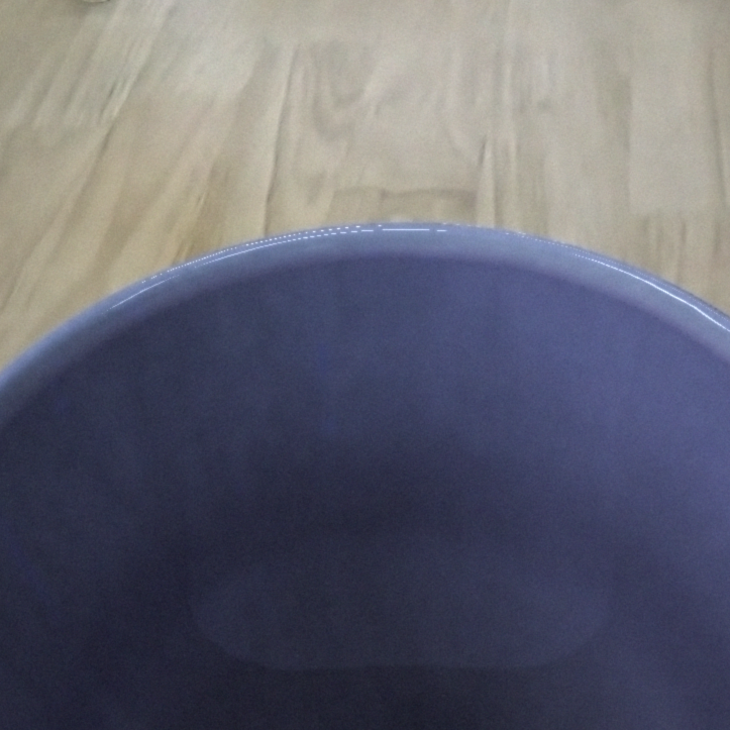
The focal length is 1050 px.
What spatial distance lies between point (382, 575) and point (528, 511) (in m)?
0.027

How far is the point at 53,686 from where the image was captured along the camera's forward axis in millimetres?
111

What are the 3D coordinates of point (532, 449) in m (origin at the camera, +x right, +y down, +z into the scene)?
(0.020, 0.010, 0.127)

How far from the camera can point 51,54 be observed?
1.560 feet

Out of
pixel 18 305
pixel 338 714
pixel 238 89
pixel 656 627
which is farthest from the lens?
pixel 238 89

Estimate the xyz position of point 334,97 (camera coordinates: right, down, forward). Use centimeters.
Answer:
(-1.2, -10.4, 41.4)

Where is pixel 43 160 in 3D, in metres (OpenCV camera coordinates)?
(-0.125, -0.080, 0.422)

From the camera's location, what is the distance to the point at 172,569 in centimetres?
12.8

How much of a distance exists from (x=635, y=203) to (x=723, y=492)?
0.250m

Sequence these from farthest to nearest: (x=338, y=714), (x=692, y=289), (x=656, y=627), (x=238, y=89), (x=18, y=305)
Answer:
1. (x=238, y=89)
2. (x=18, y=305)
3. (x=692, y=289)
4. (x=338, y=714)
5. (x=656, y=627)

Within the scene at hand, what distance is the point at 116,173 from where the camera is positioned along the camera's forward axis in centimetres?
40.7

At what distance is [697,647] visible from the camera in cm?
11.8

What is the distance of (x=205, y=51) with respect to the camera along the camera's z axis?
453 millimetres

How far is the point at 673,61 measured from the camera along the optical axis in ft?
1.275

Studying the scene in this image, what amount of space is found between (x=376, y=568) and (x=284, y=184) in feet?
0.837

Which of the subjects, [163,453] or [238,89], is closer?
[163,453]

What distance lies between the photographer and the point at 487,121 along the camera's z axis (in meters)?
0.385

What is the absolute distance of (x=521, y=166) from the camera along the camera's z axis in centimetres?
36.5

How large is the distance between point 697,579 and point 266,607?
60 mm

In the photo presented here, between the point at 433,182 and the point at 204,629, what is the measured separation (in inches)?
9.99

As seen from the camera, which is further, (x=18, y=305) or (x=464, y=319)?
(x=18, y=305)

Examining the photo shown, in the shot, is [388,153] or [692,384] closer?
[692,384]

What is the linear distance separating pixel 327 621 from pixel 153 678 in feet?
0.098
